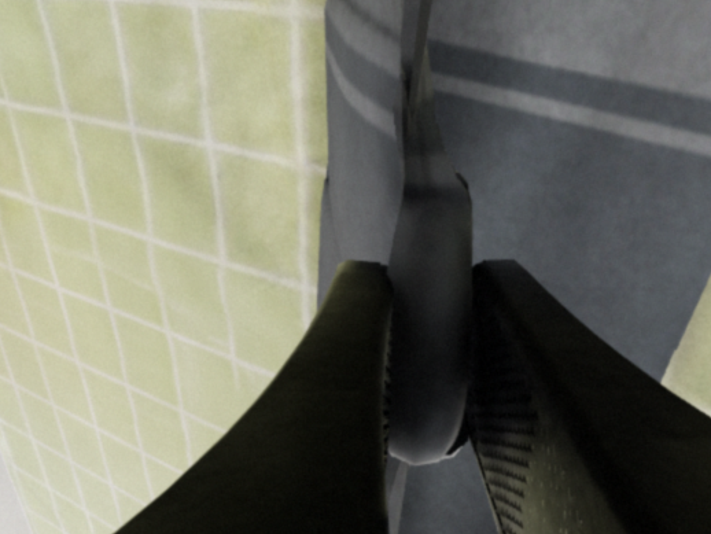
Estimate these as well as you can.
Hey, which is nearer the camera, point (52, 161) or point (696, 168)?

point (696, 168)

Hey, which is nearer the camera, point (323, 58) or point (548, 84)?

point (548, 84)

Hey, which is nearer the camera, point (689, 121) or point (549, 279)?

point (689, 121)

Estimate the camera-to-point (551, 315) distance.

approx. 69 millimetres

